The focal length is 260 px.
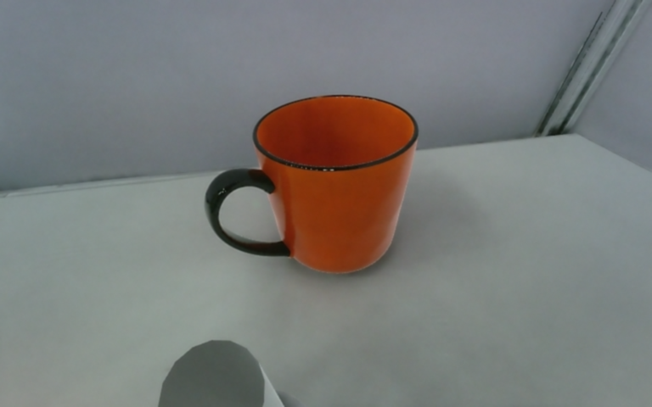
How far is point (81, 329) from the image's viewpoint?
0.494ft

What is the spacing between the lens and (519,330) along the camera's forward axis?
141mm

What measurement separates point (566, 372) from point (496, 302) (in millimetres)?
40

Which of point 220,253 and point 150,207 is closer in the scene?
point 220,253

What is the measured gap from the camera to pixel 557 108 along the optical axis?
1.073 feet

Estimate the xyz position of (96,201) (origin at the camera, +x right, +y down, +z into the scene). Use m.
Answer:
(-0.213, -0.002, 0.240)

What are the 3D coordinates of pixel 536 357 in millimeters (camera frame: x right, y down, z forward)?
(106, 78, 131)

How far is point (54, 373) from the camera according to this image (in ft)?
0.439

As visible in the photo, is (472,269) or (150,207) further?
(150,207)

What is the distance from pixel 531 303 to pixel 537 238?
59 millimetres

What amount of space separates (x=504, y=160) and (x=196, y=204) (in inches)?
11.99

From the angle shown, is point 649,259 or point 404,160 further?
point 649,259

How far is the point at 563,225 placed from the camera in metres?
0.197

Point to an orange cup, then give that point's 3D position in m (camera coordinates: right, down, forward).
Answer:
(323,203), at (-0.001, 0.000, 0.122)

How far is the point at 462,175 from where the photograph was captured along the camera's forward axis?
0.249 m

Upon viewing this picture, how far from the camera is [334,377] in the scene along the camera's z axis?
0.128m

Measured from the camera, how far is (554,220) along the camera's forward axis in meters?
0.202

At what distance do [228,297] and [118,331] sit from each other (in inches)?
2.43
